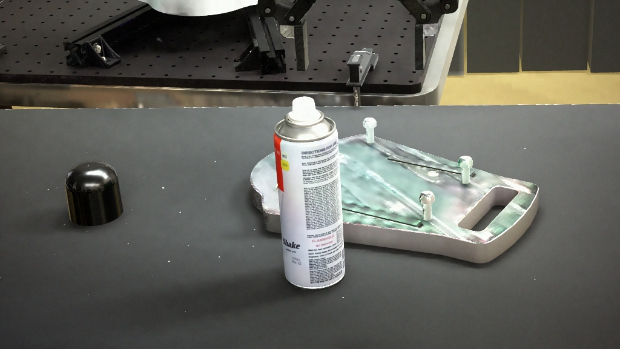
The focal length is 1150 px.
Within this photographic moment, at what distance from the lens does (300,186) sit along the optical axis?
0.938 m

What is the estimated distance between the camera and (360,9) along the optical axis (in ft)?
5.217

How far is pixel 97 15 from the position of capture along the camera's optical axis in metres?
1.628

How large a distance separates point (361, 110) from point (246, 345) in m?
0.469

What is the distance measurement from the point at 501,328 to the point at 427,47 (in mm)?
598

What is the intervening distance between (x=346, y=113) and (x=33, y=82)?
409 millimetres

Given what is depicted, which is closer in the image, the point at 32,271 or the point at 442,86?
the point at 32,271

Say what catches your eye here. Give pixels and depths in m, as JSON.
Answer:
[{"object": "mounting plate", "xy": [402, 215], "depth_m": 1.049}, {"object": "black cap", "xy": [99, 188], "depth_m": 1.098}]

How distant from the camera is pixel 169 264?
103.7cm

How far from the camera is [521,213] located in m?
1.038

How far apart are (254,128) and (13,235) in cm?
31.3

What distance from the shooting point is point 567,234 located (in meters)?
1.042

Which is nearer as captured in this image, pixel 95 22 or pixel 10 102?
pixel 10 102

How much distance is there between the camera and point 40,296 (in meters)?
1.002

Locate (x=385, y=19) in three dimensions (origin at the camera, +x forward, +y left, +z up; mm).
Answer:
(1549, -101, 209)

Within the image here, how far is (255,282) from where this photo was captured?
3.285ft

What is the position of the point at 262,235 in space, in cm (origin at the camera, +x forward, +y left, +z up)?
(107.4, 4.4, -5.7)

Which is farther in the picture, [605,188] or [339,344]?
[605,188]
